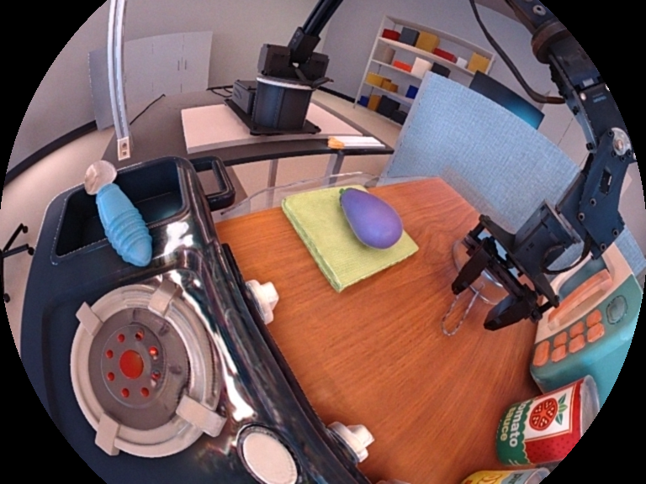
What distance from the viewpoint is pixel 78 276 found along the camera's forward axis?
70 millimetres

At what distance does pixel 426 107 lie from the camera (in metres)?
0.485

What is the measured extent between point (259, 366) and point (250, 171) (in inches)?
61.38

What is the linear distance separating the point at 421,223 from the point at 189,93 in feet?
2.185

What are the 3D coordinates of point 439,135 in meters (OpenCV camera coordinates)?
(0.298, -0.272, 0.474)

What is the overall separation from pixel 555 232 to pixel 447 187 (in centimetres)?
29.1

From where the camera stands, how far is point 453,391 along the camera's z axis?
0.123m

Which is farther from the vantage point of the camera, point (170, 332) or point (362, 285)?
point (362, 285)

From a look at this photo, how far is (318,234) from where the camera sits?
18.7 centimetres

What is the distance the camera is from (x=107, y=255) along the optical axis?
8.5 centimetres

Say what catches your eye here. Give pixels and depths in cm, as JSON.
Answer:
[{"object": "tomato sauce can", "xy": [505, 416], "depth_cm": 10.2}, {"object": "purple toy eggplant", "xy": [371, 224], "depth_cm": 16.4}, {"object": "blue spoon", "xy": [133, 244], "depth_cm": 8.3}]

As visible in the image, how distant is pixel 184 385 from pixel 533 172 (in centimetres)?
53.6

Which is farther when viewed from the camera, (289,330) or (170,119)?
(170,119)

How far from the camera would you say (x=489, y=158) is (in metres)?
0.364

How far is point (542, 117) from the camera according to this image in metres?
0.837

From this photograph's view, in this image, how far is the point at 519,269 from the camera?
0.118 m

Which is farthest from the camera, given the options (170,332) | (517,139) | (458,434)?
(517,139)

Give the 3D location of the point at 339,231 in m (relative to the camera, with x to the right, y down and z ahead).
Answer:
(0.014, -0.009, 0.196)
